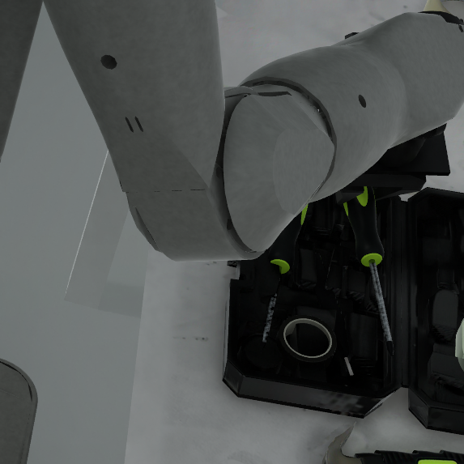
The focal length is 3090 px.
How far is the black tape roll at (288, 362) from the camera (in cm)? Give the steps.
True size ≈ 5.2 cm
Edge pixels: (277, 344), (336, 340)
Size in pixels = sqrt((336 - 277)^2 + (344 - 340)^2) = 59 px
Distance = focal length * true size / size in pixels = 3090 * 5.2 / 59 = 272.3 cm
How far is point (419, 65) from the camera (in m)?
2.370
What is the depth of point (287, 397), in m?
2.590
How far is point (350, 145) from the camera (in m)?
2.218
